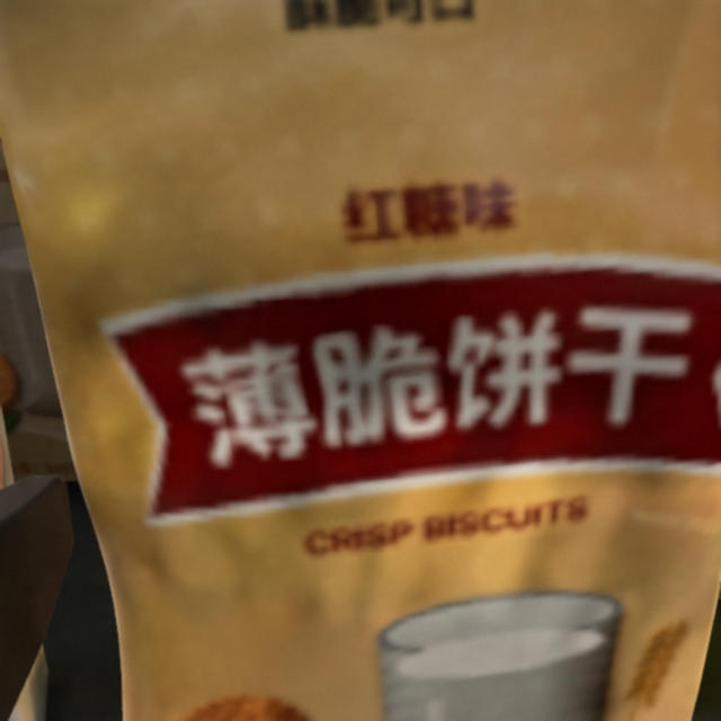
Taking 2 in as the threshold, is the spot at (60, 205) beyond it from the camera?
yes
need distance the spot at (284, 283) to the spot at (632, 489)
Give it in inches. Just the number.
1.9
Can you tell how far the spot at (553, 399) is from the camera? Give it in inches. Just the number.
3.8
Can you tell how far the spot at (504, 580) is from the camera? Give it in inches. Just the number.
4.2
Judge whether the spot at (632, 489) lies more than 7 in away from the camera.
no
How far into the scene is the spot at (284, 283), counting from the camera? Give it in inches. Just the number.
3.7
